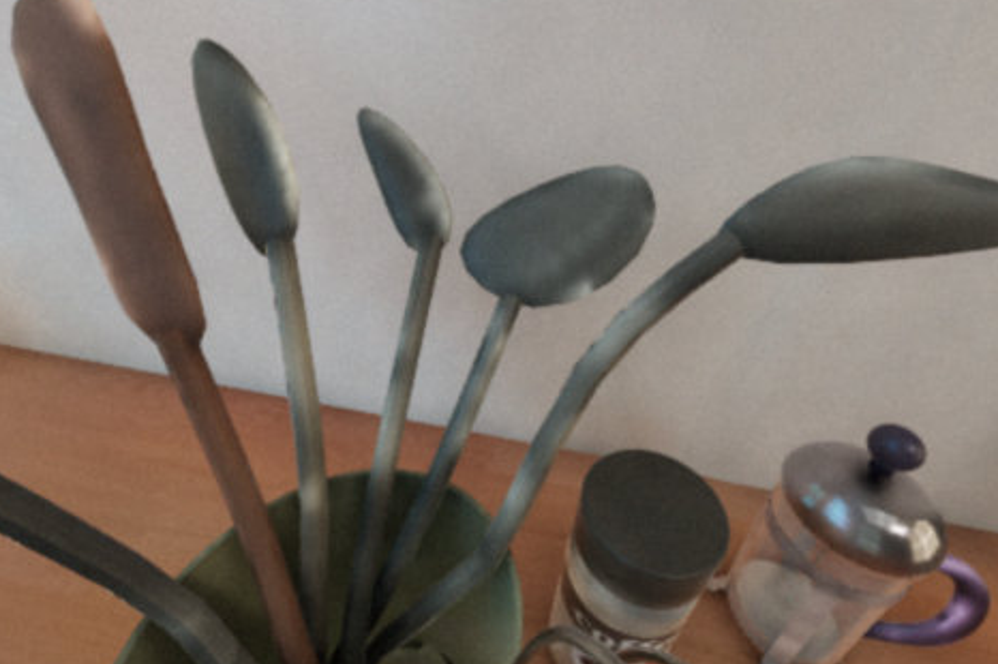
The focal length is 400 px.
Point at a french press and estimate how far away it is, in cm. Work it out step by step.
Location: (836, 487)
Edge pixels: (803, 524), (927, 493)
Apparent size = √((927 - 803)² + (524 - 493)²) = 128 px
Real size ≈ 6.1 cm
Depth = focal length × real size / apparent size = 400 × 6.1 / 128 = 19.1 cm
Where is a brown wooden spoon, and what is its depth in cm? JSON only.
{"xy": [121, 213], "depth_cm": 13.2}
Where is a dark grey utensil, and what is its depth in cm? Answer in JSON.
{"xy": [827, 208], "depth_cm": 11.8}
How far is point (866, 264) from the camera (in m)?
0.269
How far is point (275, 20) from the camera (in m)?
0.250
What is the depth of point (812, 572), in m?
0.212
